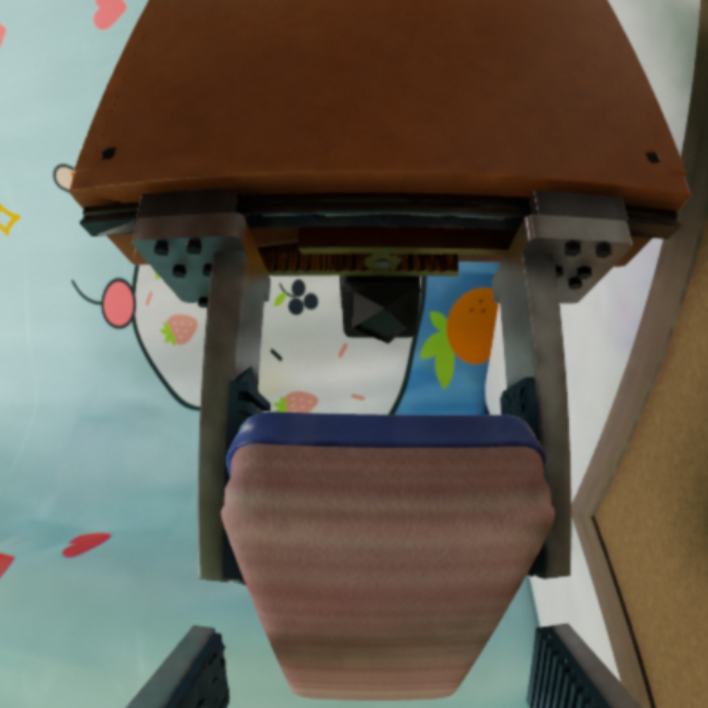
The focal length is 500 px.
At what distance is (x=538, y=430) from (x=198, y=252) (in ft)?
0.269

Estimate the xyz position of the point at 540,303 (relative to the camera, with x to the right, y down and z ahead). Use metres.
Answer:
(0.041, -0.011, 0.103)

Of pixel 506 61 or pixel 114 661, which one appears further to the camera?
pixel 114 661

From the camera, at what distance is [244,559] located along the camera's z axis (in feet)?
0.252

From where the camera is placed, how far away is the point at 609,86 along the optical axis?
0.109m

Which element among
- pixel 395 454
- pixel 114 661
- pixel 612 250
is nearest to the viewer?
pixel 395 454

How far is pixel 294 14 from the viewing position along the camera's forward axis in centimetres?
12.0

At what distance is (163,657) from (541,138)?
432 millimetres

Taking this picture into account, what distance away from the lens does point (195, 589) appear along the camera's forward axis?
0.383 metres

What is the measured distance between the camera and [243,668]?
0.338 metres

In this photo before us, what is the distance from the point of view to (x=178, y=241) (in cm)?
10.4

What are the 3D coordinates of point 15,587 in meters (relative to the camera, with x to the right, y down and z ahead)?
(-0.326, 0.228, 0.365)

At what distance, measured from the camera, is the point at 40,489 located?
0.532 meters

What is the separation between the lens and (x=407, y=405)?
23.50 inches

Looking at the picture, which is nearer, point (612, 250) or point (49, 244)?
point (612, 250)

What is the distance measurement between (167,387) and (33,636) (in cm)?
36.3

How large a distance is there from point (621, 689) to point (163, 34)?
0.660 feet
